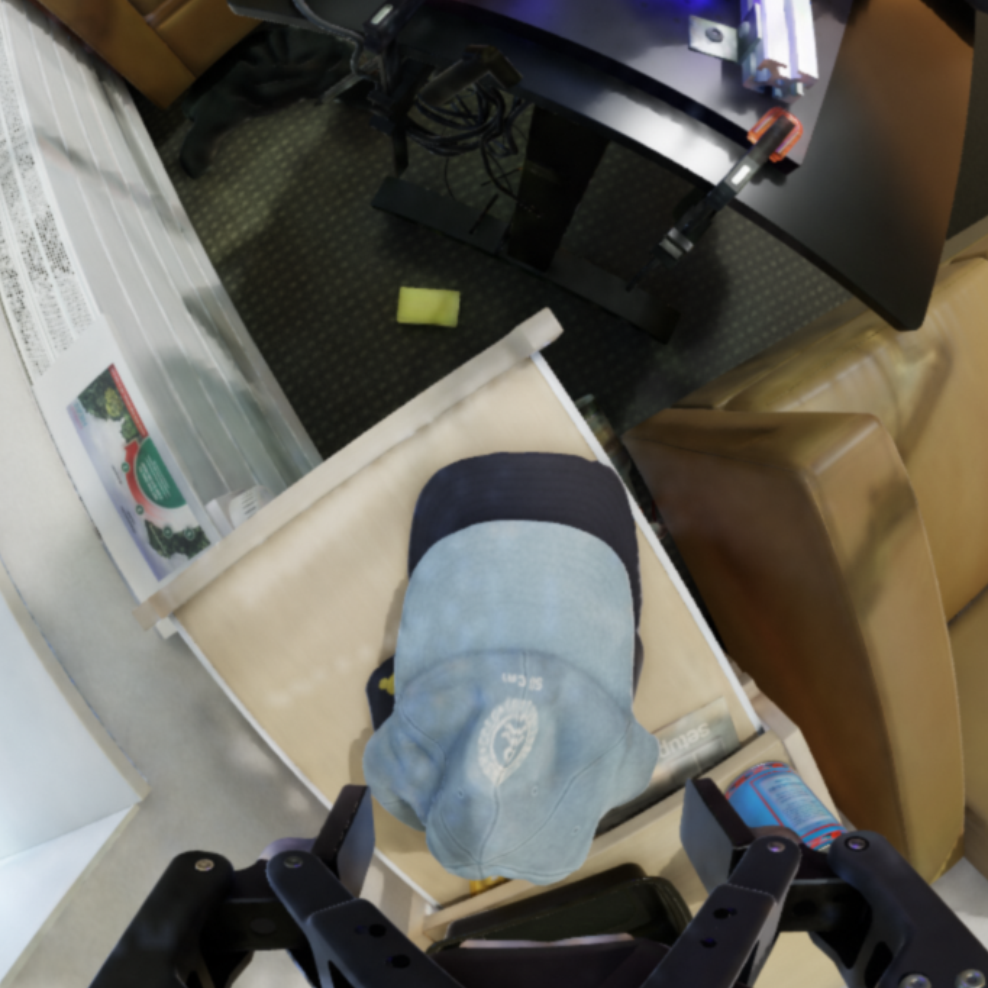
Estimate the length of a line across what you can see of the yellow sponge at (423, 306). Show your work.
True span ≈ 11.5 cm
Opposite edges: (398, 304), (458, 309)
Span in pixels = sqrt((458 - 398)^2 + (309 - 304)^2) = 60 px
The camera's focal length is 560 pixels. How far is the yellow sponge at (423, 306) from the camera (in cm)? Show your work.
Depth = focal length * true span / span in pixels = 560 * 11.5 / 60 = 107.3 cm
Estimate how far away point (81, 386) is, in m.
0.447
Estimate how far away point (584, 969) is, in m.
0.067
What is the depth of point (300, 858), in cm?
9.4
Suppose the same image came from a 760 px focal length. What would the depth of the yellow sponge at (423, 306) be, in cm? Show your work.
Depth = focal length * true span / span in pixels = 760 * 11.5 / 60 = 145.7 cm
